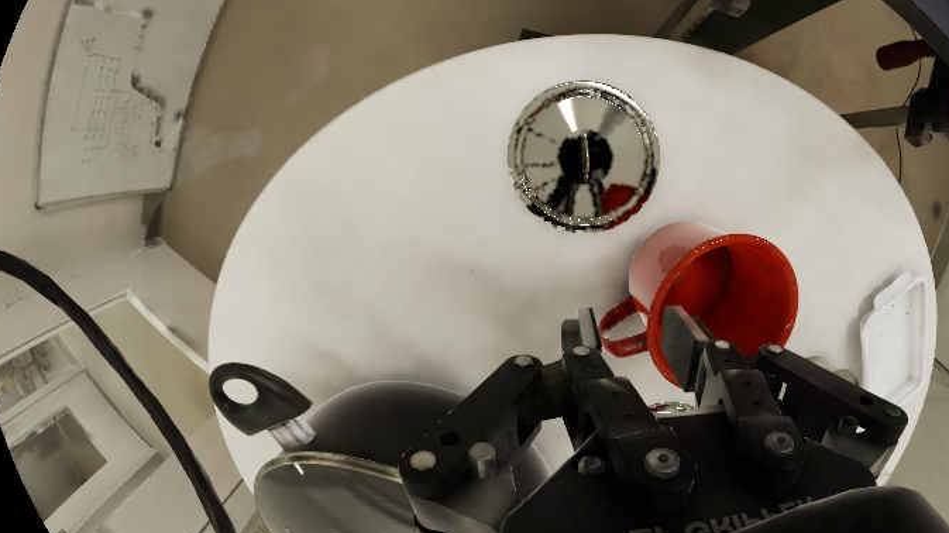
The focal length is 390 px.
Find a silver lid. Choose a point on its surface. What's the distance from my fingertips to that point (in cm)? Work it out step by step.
Where the fingertips would meet: pixel (626, 326), depth ≈ 16.3 cm
Silver lid: pixel (602, 138), depth ≈ 23.8 cm
Ahead = object depth − fingertip depth = 23.8 − 16.3 = 7.5 cm
Right of the fingertips ≈ 0.4 cm
Down from the fingertips ≈ -10.4 cm
Straight-line distance = √(ahead² + right² + down²) = √(7.5² + 0.4² + (-10.4)²) = 12.8 cm
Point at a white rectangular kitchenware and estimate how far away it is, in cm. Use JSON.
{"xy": [897, 361], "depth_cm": 27.2}
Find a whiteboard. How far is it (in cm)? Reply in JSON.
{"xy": [127, 126], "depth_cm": 69.6}
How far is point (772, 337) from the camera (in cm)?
19.1
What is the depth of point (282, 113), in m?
0.938
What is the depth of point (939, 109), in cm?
15.5
